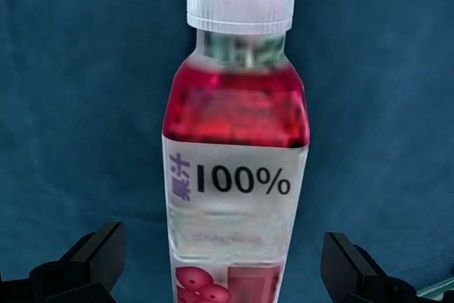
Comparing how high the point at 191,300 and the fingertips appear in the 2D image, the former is lower.
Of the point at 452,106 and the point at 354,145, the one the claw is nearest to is the point at 354,145.
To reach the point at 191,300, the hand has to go left.
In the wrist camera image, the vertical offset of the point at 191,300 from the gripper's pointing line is 4.1 cm down.
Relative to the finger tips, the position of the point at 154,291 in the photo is lower.
